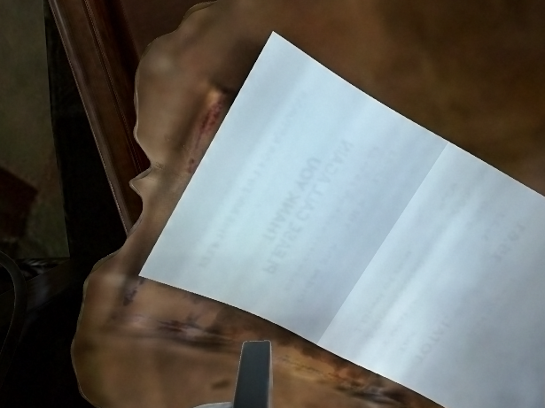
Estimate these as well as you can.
What's the camera's distance to the white paper slip at (431, 239)? Report lengths in cm. Answer: 19.1
How much distance lies between the white paper slip at (431, 239) and the point at (74, 224), point to point? Report lengths in cm. Answer: 41.9
How far does the point at (69, 182) lie from the point of view of this shot? Report lengths in cm. Answer: 53.4
Looking at this photo, what's the depth of the point at (544, 129)? Report lengths in cm. Answer: 17.7
Which sits in front relative to the camera, the point at (17, 104) or the point at (421, 176)? Answer: point at (421, 176)
Could you estimate how far the point at (197, 113) is from the camera? Report lengths in cm. Answer: 17.2
